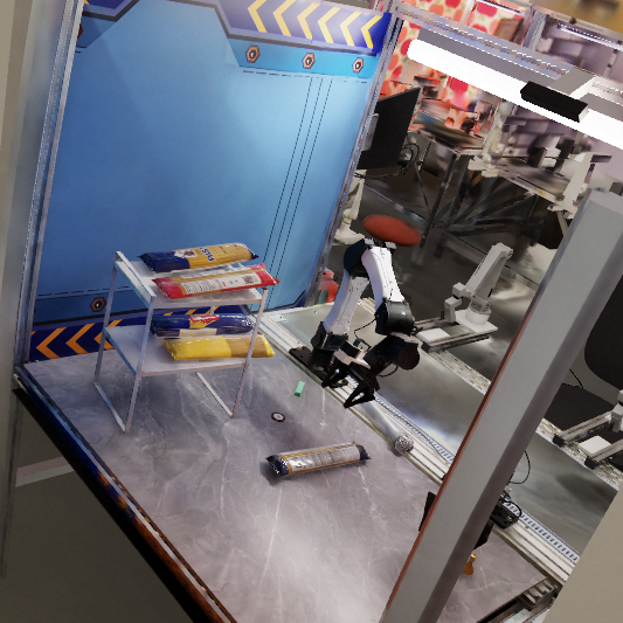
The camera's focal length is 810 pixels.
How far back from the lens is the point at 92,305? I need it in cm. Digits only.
209
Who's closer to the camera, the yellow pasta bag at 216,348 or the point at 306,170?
yellow pasta bag at 216,348
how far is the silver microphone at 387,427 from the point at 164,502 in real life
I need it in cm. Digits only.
68
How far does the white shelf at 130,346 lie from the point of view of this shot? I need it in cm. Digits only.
184
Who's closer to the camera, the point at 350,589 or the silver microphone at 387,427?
point at 350,589
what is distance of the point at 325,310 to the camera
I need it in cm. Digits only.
269
